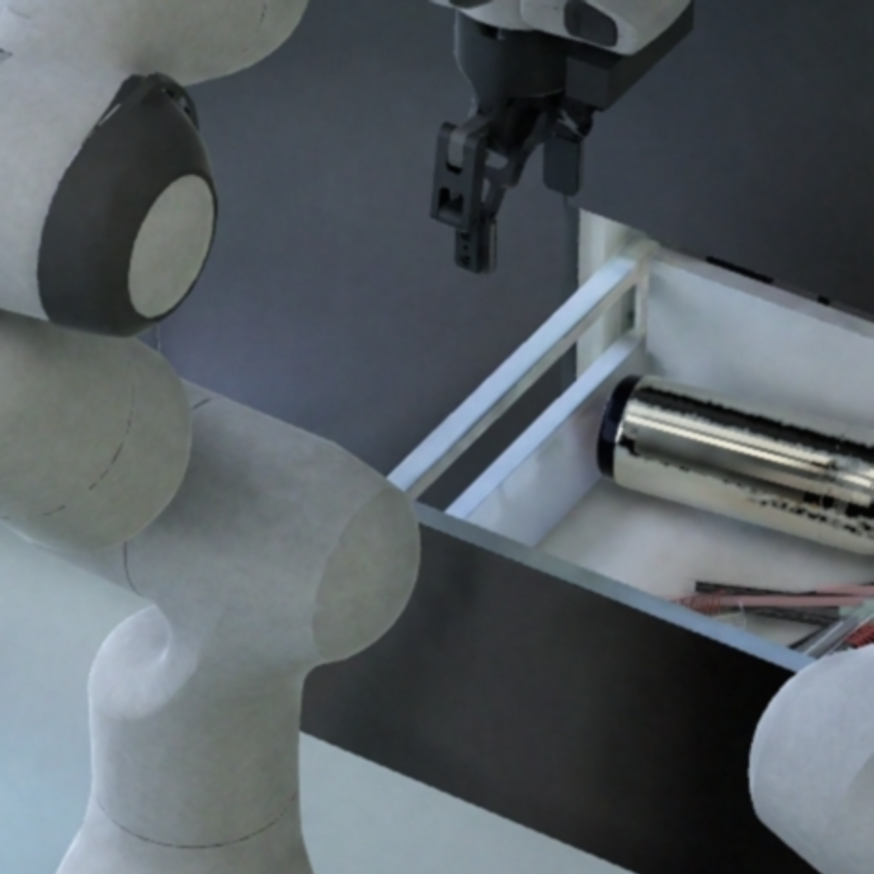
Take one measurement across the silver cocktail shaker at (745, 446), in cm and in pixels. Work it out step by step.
Physical size: about 7.1 cm
Edges: (729, 516), (757, 402)
Size in pixels = sqrt((757 - 729)^2 + (516 - 402)^2) = 117 px
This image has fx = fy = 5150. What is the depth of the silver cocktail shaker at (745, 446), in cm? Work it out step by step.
Depth = focal length * physical size / size in pixels = 5150 * 7.1 / 117 = 312.5 cm
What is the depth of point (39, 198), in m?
2.271
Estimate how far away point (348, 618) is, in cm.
254.2
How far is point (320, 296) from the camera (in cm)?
330.5
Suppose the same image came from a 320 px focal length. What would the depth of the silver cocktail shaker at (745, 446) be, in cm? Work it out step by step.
Depth = focal length * physical size / size in pixels = 320 * 7.1 / 117 = 19.4 cm
